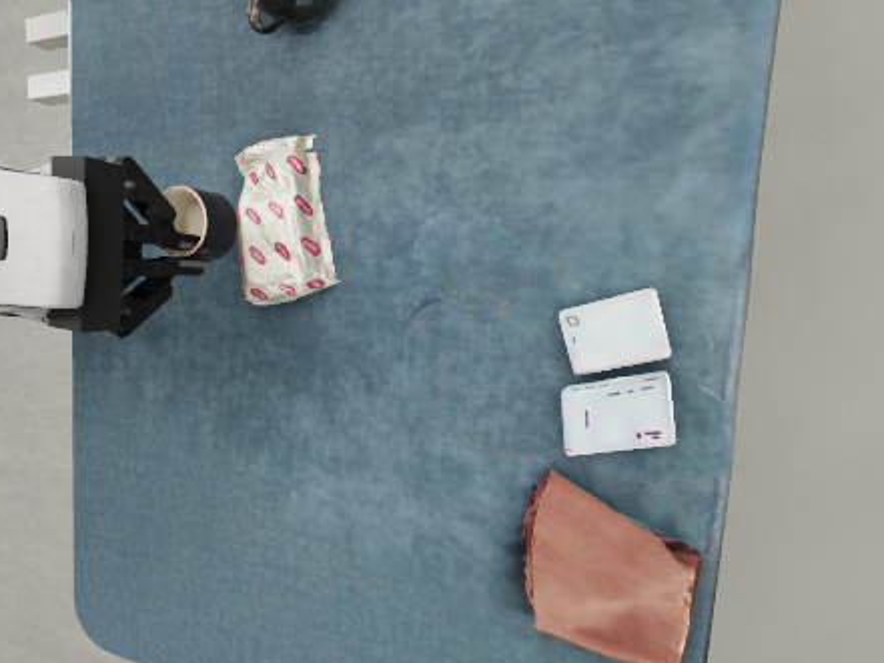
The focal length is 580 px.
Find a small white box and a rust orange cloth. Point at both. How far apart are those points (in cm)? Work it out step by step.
Small white box: pixel (640, 311), depth ≈ 42.7 cm
Rust orange cloth: pixel (586, 585), depth ≈ 46.3 cm
Gap across the image ≈ 21.9 cm
Depth gap = 46.3 - 42.7 = 3.6 cm
Straight-line distance = √(gap across the image² + depth gap²) = √(21.9² + 3.6²) = 22.2 cm
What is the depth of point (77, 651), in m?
1.89
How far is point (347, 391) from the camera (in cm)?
55.9
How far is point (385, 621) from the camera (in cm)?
56.5
